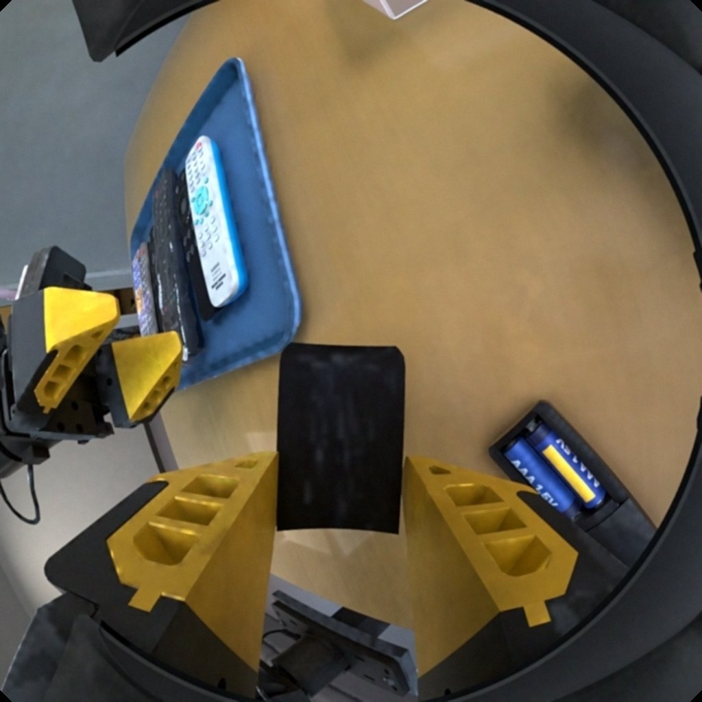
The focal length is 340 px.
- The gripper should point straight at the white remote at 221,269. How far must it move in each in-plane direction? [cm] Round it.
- Left: 9 cm, then up: 3 cm
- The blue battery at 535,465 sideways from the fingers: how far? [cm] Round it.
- Right: 8 cm
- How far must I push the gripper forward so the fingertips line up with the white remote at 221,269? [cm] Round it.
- About 16 cm
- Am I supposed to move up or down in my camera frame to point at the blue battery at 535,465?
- Down
